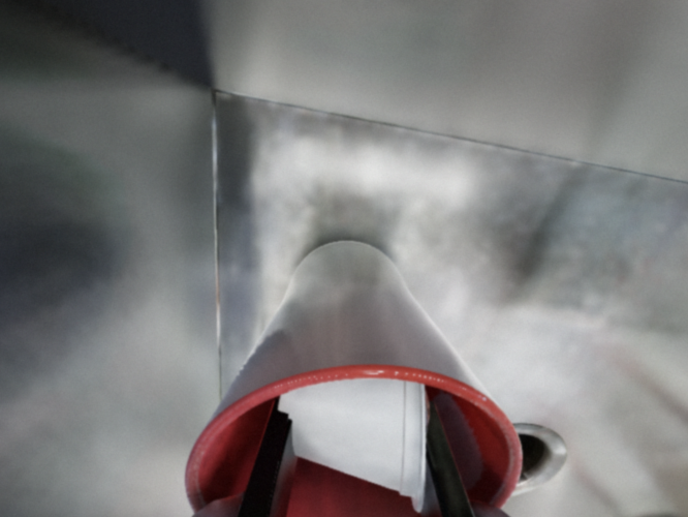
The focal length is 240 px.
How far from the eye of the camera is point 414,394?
7.0 cm

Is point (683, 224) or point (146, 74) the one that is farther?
point (683, 224)

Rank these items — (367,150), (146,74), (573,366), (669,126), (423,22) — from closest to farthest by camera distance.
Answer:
(423,22), (669,126), (146,74), (367,150), (573,366)

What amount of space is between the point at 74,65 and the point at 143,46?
0.84 inches

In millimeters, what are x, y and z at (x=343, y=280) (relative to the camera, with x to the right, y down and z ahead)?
(1, 9, 96)

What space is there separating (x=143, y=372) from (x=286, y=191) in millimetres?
110

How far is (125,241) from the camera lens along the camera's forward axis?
0.091m

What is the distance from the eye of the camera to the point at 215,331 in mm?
175

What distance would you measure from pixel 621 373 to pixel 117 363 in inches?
13.49

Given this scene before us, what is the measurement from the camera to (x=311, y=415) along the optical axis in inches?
2.95

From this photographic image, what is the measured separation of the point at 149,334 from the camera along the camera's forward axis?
0.363ft

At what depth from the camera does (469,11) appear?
0.108 ft

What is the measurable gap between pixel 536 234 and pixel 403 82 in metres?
0.142

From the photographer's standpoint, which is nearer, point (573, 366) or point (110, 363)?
point (110, 363)

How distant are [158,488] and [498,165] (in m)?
0.260

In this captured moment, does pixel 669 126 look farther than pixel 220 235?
No

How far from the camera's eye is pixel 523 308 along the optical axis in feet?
0.569

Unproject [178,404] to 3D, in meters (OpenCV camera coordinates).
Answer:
(-0.093, 0.083, 0.143)

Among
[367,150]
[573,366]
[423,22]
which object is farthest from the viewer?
[573,366]

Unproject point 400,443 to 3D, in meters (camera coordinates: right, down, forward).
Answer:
(0.016, 0.051, 0.067)

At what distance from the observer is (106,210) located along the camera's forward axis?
82mm

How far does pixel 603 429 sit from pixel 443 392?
0.269 meters

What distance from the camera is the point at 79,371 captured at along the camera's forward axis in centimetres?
8.2
